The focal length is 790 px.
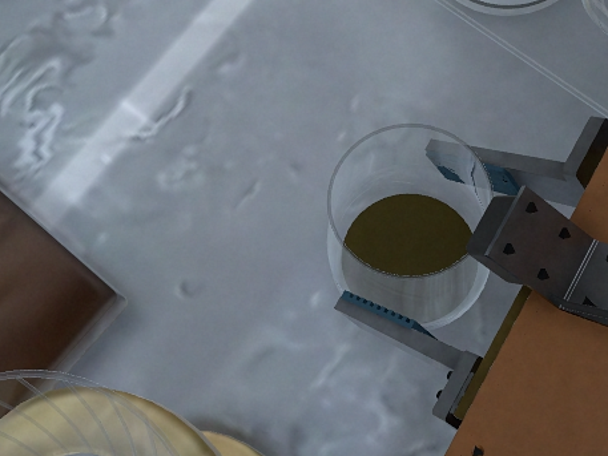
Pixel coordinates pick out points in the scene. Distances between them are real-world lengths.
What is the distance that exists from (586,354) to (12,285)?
307mm

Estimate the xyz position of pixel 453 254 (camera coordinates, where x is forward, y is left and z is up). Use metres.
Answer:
(0.386, -0.072, -0.013)

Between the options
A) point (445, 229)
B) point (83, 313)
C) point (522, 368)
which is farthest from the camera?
point (83, 313)

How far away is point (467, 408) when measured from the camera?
10.97 inches

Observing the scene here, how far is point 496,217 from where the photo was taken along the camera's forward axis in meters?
0.270

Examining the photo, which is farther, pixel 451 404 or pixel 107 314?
pixel 107 314

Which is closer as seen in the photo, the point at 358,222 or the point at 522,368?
the point at 522,368

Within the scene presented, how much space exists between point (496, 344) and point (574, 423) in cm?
4.2

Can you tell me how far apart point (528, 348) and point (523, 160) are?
87 mm

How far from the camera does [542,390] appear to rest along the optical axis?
0.860 ft

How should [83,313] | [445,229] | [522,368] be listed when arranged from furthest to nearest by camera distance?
[83,313] → [445,229] → [522,368]

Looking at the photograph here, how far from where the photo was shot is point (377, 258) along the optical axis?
0.390 m

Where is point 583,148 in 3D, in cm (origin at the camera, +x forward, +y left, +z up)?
(30.1, -10.5, 3.0)

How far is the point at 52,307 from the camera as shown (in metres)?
0.428

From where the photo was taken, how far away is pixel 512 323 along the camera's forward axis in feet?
0.934

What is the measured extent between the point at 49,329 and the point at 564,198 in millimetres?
271

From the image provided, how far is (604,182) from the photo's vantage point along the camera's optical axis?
0.938 ft

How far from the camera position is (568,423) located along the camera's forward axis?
0.827 ft

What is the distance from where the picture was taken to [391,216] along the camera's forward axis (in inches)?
15.54

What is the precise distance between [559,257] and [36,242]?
291 mm

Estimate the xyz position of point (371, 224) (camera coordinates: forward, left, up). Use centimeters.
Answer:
(39.5, -3.4, 0.2)
